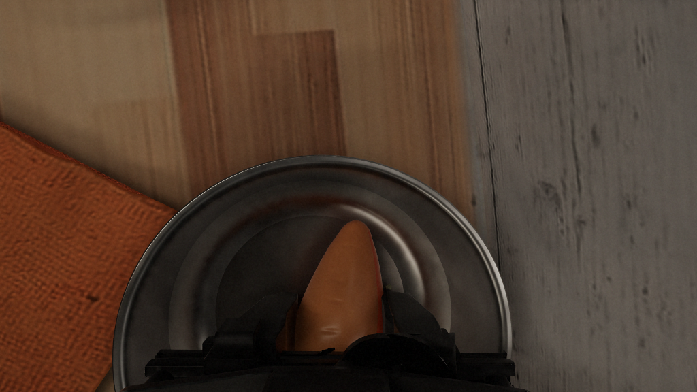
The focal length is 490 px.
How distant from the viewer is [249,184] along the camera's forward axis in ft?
0.473

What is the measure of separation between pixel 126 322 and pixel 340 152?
0.096 meters

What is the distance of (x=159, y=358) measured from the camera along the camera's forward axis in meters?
0.137

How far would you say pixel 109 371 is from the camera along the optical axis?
0.183 meters

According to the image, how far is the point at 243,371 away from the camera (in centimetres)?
11.5

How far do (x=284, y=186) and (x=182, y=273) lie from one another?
4.7 cm

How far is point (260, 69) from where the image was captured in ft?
0.605

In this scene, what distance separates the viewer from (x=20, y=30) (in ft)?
0.562

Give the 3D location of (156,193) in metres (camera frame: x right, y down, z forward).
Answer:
(-0.072, -0.001, 0.182)

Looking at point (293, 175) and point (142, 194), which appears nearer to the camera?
point (293, 175)

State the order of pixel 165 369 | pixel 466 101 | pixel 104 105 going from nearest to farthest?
pixel 165 369, pixel 104 105, pixel 466 101

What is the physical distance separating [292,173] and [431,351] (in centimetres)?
6.5

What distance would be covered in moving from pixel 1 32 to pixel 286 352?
0.148 metres

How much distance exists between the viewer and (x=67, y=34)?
0.570 ft

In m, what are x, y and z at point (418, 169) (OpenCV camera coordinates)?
(0.028, -0.011, 0.196)

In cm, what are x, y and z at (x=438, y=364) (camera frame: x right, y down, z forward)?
(2.3, 4.2, 12.3)

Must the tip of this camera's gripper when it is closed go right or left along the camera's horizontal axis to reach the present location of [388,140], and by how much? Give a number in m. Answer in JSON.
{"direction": "right", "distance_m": 0.019}

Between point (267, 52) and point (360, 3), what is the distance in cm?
4.1

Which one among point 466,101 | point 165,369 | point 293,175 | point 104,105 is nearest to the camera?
point 165,369

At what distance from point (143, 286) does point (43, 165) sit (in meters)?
0.063

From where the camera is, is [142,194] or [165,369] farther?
[142,194]

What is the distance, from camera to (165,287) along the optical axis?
16.1 centimetres

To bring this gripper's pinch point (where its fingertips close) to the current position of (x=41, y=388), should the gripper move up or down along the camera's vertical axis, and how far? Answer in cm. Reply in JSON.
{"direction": "down", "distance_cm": 2.2}

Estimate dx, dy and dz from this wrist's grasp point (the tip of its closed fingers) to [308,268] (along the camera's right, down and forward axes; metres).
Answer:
(-0.012, -0.017, 0.011)

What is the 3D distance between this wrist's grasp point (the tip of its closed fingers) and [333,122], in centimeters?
7.5

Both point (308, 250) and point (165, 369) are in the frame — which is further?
point (308, 250)

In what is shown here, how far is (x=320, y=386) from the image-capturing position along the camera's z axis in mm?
105
